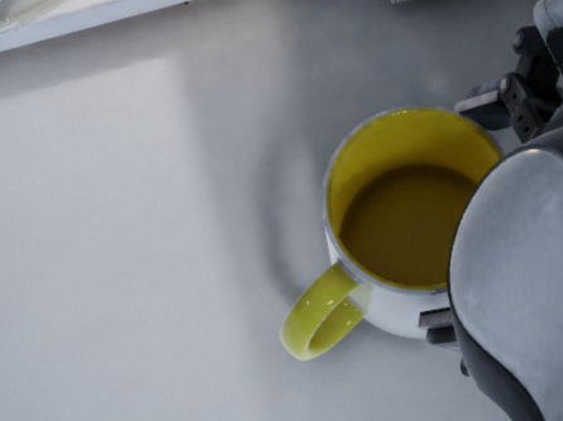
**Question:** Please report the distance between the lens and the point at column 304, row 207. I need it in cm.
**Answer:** 138cm.

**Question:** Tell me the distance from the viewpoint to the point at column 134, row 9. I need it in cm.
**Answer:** 138cm.

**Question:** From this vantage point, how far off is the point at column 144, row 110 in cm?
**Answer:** 139cm.

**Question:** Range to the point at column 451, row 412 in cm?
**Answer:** 135cm.

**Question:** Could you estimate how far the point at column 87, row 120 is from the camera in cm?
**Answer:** 139cm.

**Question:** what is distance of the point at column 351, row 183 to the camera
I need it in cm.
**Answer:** 134cm.

